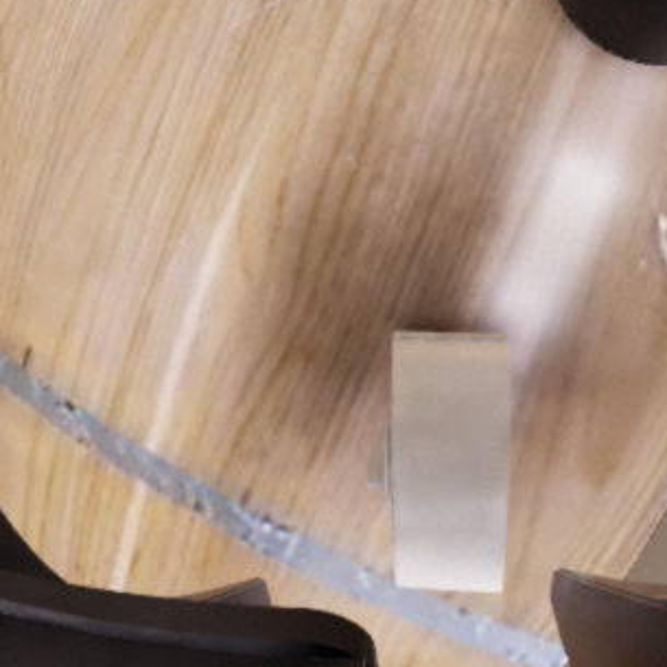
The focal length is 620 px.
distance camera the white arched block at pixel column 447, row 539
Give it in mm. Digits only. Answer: 163
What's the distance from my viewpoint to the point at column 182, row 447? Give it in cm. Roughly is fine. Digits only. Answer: 28
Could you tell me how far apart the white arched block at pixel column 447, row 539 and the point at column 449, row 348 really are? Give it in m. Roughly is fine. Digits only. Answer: 0.07
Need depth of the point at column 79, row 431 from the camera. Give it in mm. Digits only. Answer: 299
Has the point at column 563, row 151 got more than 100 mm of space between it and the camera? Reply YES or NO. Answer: YES
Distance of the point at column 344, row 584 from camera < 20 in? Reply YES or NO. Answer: YES
